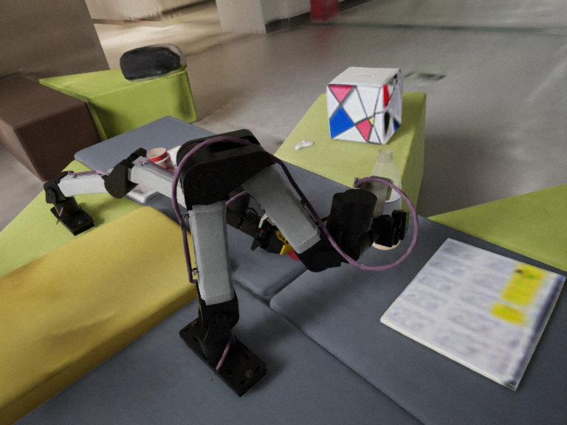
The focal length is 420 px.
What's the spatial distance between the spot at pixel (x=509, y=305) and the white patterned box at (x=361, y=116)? 0.821 m
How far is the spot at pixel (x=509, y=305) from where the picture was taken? 0.799 m
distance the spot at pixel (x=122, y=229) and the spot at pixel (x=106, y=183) 0.141 m
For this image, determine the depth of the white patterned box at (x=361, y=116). 1.426 m
